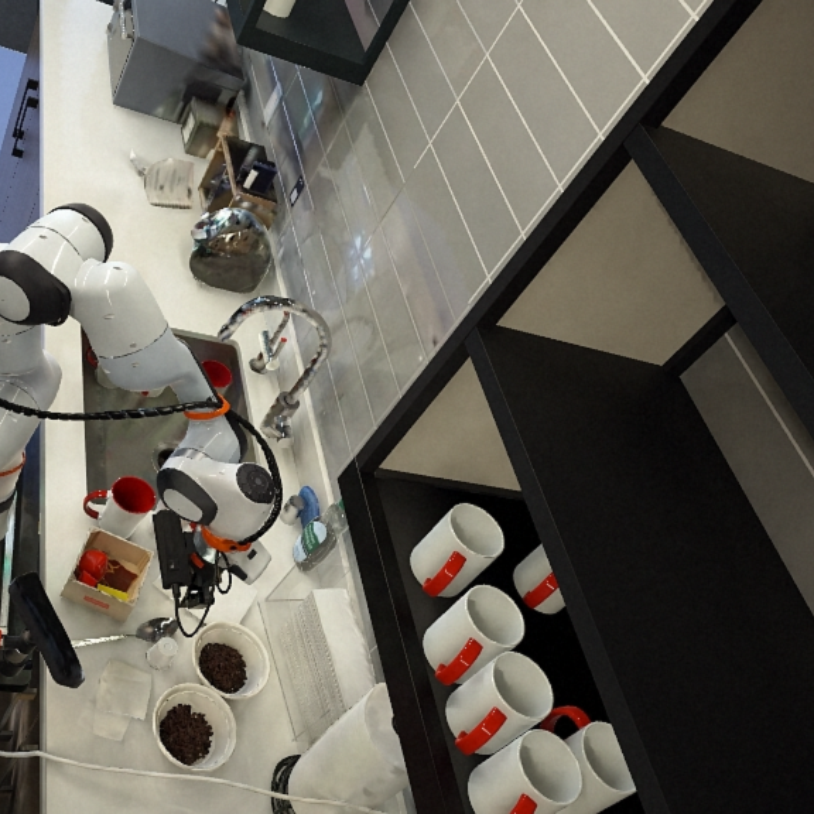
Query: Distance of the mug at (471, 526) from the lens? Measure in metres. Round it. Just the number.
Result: 1.3
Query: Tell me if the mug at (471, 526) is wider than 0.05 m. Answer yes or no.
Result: yes
